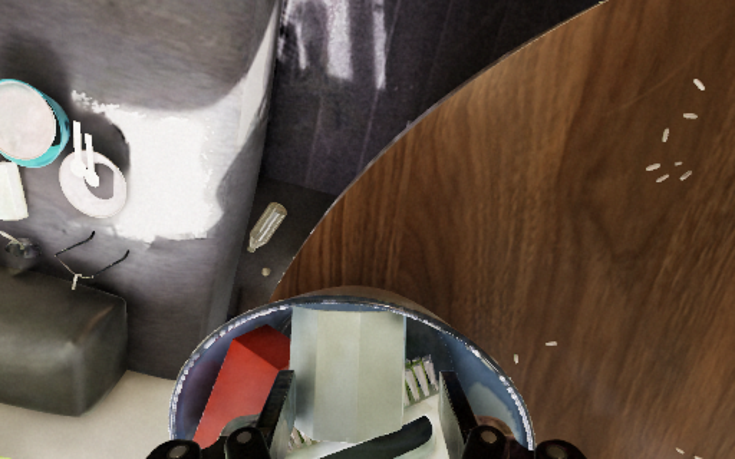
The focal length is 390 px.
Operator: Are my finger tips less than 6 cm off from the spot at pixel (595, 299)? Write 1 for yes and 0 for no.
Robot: 0
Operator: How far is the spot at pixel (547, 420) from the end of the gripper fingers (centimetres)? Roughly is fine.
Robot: 15
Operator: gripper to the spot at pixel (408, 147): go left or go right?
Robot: right
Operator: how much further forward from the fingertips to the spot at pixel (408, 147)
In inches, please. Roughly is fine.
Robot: 2
